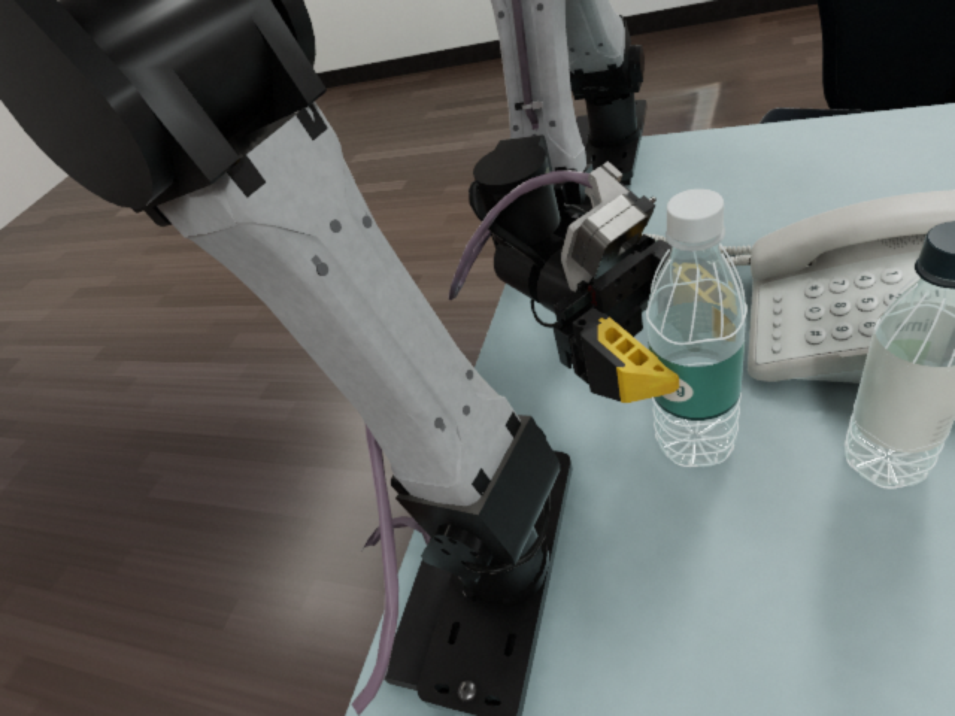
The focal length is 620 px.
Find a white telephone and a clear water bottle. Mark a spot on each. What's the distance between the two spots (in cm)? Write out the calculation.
White telephone: pixel (918, 220), depth ≈ 49.4 cm
Clear water bottle: pixel (703, 313), depth ≈ 36.5 cm
Offset across the image ≈ 23.6 cm
Depth offset = 49.4 - 36.5 = 12.9 cm
Total distance = √(offset across the image² + depth offset²) = √(23.6² + 12.9²) = 26.9 cm
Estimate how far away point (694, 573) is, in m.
0.43
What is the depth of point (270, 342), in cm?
202.3
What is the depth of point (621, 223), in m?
0.39
